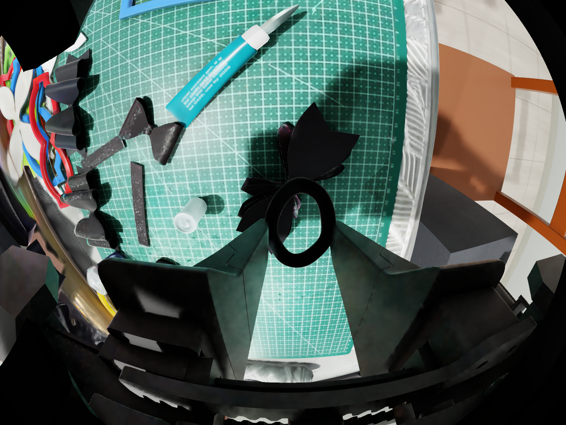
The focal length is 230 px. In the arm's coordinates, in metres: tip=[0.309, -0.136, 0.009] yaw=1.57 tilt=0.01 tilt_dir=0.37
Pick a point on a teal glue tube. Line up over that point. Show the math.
Teal glue tube: pixel (229, 56)
Spot straight below the gripper: (293, 197)
Offset right in the image: about -0.041 m
Offset up in the image: about 0.091 m
Image right, in the arm's axes = (cos(yaw), sin(yaw)) = (cos(1.57), sin(1.57)) = (0.001, 1.000)
Image up, in the arm's axes = (-sin(yaw), cos(yaw)) = (-1.000, 0.001)
Move = offset right * image right + offset up * image up = -0.041 * (0.001, 1.000) + 0.091 * (-1.000, 0.001) = (-0.091, -0.041) m
Target = tip + move = (0.309, -0.136) + (-0.091, -0.041) = (0.218, -0.177) m
Length of the move = sqrt((-0.091)^2 + (-0.041)^2) = 0.100 m
Lined up before moving (within 0.02 m)? 0.100 >= 0.02, so no
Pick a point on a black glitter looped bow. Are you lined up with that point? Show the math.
Black glitter looped bow: pixel (83, 185)
Spot straight below the gripper: (293, 197)
Offset right in the image: about -0.184 m
Offset up in the image: about 0.009 m
Image right, in the arm's axes = (cos(yaw), sin(yaw)) = (cos(1.57), sin(1.57)) = (0.001, 1.000)
Image up, in the arm's axes = (-sin(yaw), cos(yaw)) = (-1.000, 0.001)
Move = offset right * image right + offset up * image up = -0.184 * (0.001, 1.000) + 0.009 * (-1.000, 0.001) = (-0.009, -0.184) m
Target = tip + move = (0.309, -0.136) + (-0.009, -0.184) = (0.300, -0.320) m
Length of the move = sqrt((-0.009)^2 + (-0.184)^2) = 0.184 m
Lined up (within 0.02 m)? 0.184 >= 0.02, so no
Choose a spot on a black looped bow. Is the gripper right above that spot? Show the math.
Black looped bow: pixel (76, 78)
Spot straight below the gripper: (293, 197)
Offset right in the image: about -0.169 m
Offset up in the image: about 0.100 m
Image right, in the arm's axes = (cos(yaw), sin(yaw)) = (cos(1.57), sin(1.57)) = (0.001, 1.000)
Image up, in the arm's axes = (-sin(yaw), cos(yaw)) = (-1.000, 0.001)
Move = offset right * image right + offset up * image up = -0.169 * (0.001, 1.000) + 0.100 * (-1.000, 0.001) = (-0.100, -0.169) m
Target = tip + move = (0.309, -0.136) + (-0.100, -0.169) = (0.209, -0.305) m
Length of the move = sqrt((-0.100)^2 + (-0.169)^2) = 0.196 m
Lined up (within 0.02 m)? 0.196 >= 0.02, so no
